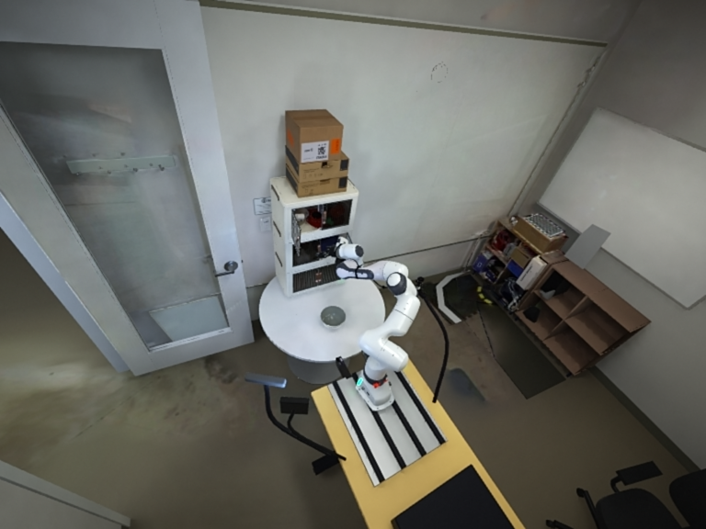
Measured from the camera, the closer of the bowl at 332,312 and the cardboard box at 302,127 is the cardboard box.
Side to side, the width of the cardboard box at 302,127 is about 0.32 meters.
The z-distance from the camera to the white cabinet at 303,269 is 2.17 meters.
